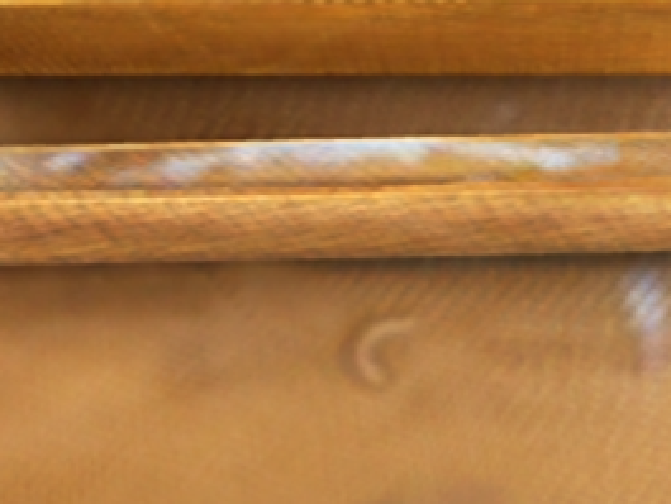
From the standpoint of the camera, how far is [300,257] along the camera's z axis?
538 mm

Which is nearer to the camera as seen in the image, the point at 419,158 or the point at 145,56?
the point at 419,158

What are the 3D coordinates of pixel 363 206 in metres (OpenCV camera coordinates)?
(0.008, -0.012, 0.506)

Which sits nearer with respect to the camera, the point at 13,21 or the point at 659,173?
the point at 659,173

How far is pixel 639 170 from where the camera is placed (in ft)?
1.644

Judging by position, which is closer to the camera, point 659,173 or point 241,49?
point 659,173

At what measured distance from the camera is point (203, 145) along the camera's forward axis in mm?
507

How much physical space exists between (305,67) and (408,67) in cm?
3.1

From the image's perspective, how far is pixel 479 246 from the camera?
1.751 ft

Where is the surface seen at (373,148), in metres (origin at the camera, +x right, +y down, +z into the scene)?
(0.010, -0.028, 0.505)

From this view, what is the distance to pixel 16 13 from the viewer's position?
53.2 centimetres

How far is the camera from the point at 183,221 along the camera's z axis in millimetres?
514

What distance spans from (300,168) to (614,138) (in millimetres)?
85

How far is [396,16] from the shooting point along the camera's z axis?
0.532 meters

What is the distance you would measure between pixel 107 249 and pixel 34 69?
0.219 ft

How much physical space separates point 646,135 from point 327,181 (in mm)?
87

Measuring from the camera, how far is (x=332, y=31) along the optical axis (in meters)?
0.540
